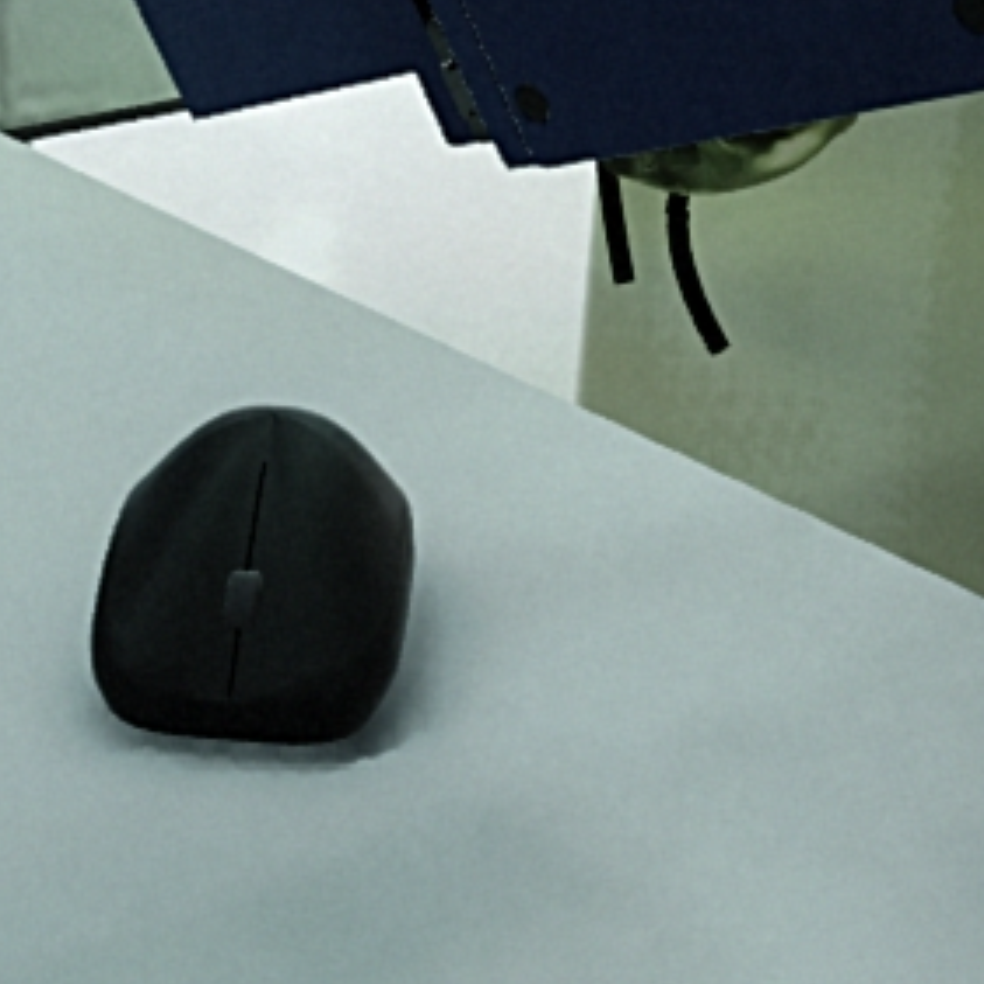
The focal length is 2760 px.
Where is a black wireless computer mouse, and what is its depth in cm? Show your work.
Pixel: (232, 618)
Opposite edges: (105, 555), (412, 589)
Size in the image = √((412 − 105)² + (589 − 555)²) = 309 px
Actual size ≈ 5.5 cm
Depth = focal length × actual size / size in the image = 2760 × 5.5 / 309 = 49.1 cm
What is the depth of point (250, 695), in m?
0.469
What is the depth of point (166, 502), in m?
0.497
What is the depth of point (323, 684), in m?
0.469
